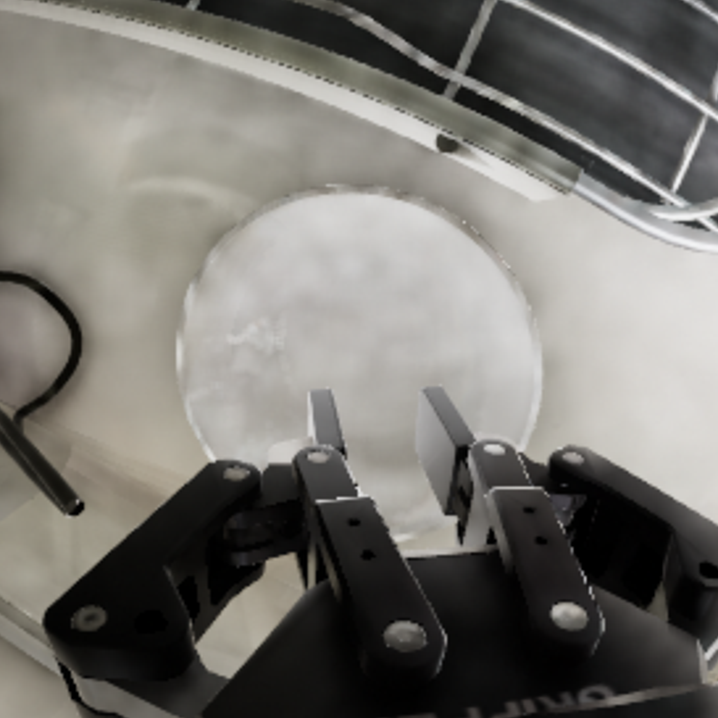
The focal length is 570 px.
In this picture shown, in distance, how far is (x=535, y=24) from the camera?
0.550 feet

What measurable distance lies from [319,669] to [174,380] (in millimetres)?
206

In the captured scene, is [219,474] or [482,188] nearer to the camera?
[219,474]

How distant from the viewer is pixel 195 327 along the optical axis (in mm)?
214

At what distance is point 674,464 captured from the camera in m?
0.223

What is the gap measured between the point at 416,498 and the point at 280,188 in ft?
0.446

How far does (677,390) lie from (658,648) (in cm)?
16.5

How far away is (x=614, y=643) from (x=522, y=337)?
0.413 ft

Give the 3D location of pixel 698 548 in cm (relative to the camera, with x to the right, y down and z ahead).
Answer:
(6.8, 3.5, 9.6)

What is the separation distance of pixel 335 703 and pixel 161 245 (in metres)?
0.216

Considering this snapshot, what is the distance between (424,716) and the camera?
65 millimetres

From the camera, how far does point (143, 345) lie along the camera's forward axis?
25.7cm

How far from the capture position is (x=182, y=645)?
0.074 m

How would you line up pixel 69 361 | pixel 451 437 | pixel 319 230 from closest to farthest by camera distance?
pixel 451 437, pixel 319 230, pixel 69 361

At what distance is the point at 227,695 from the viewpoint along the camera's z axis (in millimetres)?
68

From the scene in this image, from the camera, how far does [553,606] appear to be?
3.08 inches

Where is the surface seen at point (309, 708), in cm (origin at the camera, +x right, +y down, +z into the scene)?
(-0.5, 4.6, 6.6)

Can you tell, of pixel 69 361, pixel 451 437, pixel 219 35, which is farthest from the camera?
pixel 69 361

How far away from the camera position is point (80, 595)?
0.078m

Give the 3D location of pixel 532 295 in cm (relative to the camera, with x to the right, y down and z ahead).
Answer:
(6.8, -2.5, 21.8)

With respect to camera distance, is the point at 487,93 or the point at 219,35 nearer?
the point at 219,35

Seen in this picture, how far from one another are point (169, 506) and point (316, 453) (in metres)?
0.035

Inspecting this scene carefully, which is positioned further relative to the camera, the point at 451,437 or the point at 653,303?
the point at 653,303
